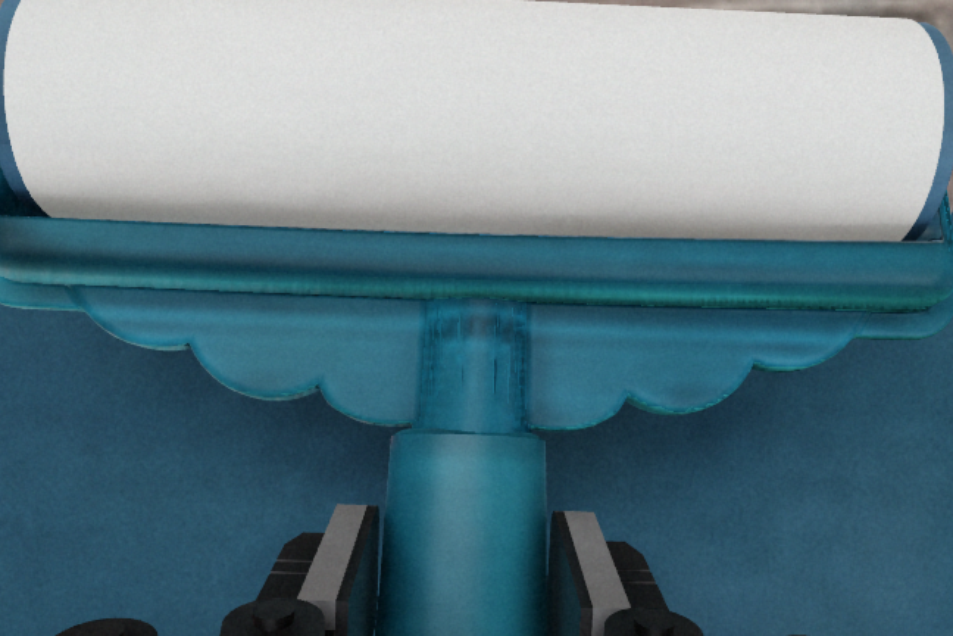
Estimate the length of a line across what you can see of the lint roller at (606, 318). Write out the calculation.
Physical span ≈ 15.0 cm
Edges: (91, 318), (951, 318)
Span in pixels = 951 − 91 = 860 px
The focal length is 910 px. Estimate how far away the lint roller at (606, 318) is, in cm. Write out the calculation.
Depth = focal length × physical span ÷ span in pixels = 910 × 15.0 ÷ 860 = 15.9 cm
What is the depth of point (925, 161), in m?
0.153
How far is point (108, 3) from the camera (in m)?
0.152
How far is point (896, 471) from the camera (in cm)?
24.6
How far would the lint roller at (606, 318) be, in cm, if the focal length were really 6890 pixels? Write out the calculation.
Depth = focal length × physical span ÷ span in pixels = 6890 × 15.0 ÷ 860 = 120.2 cm
